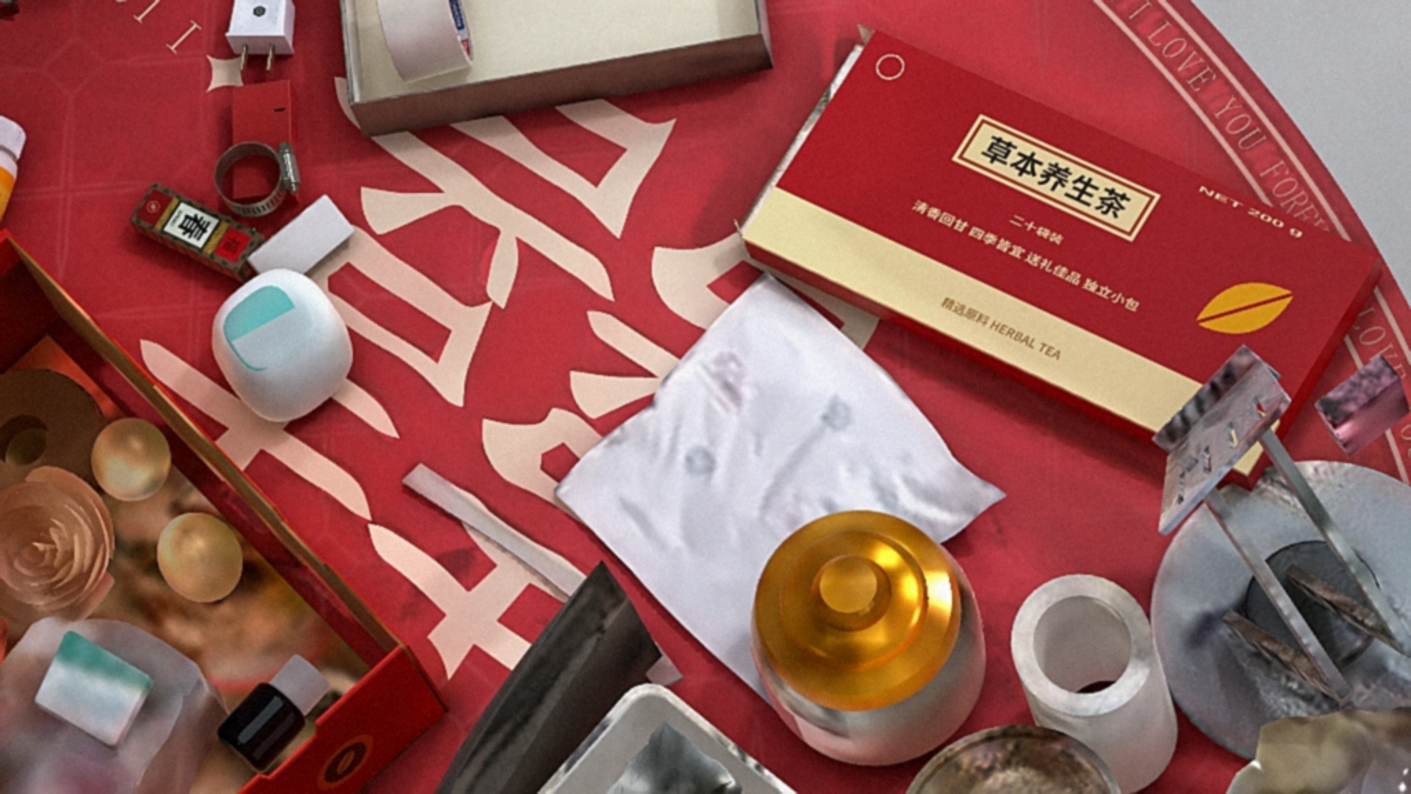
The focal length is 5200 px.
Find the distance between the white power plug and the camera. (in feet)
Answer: About 8.6 ft.
